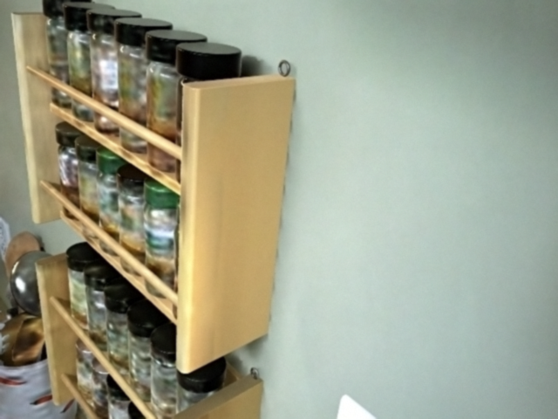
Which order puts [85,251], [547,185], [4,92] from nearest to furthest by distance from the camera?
1. [547,185]
2. [85,251]
3. [4,92]

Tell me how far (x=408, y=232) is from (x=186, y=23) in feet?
0.905

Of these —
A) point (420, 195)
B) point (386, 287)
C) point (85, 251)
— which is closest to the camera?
point (420, 195)

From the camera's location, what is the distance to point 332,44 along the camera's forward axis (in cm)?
36.4

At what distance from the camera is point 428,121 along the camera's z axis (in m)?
0.324

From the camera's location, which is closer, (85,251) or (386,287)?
(386,287)

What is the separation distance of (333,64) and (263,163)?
8.9cm

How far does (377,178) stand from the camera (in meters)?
0.363

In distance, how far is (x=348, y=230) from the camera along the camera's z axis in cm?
39.3

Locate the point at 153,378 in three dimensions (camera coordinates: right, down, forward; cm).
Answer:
(-12.6, 16.9, 54.6)

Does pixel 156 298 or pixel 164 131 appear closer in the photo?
pixel 164 131

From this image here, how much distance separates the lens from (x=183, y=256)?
0.396m

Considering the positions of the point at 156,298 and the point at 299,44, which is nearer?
the point at 299,44

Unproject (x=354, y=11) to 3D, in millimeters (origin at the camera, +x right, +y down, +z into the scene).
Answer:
(48, -125, 345)

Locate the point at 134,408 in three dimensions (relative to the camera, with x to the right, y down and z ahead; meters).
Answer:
(-0.167, 0.230, 0.630)

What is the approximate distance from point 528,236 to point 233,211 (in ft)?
0.663

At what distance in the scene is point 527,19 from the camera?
0.885ft

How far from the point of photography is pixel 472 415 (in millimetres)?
350

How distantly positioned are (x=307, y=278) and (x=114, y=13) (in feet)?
0.924

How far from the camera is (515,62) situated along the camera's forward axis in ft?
0.914

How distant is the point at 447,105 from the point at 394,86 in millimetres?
38

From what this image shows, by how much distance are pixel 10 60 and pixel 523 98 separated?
803 mm

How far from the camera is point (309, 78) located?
15.25 inches
